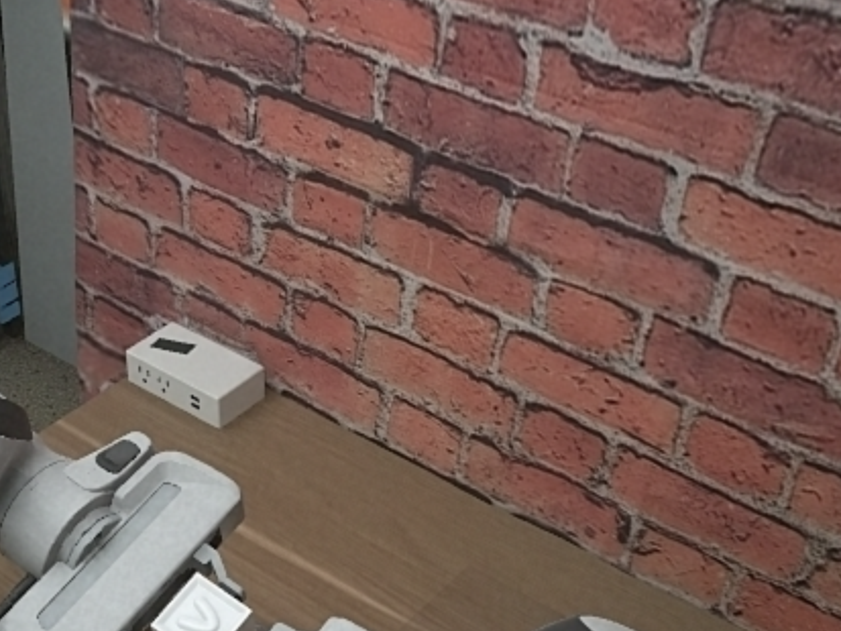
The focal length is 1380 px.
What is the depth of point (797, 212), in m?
1.028
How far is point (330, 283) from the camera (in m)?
1.394
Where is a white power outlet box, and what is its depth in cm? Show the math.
Position in the image: (218, 399)
Opposite edges: (138, 343), (253, 404)
Apparent size = √((253 - 138)² + (404 - 343)²) = 130 px
Physical size ≈ 14.7 cm
Depth = focal length · physical size / apparent size = 1380 · 14.7 / 130 = 156.0 cm
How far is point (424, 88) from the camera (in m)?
1.204
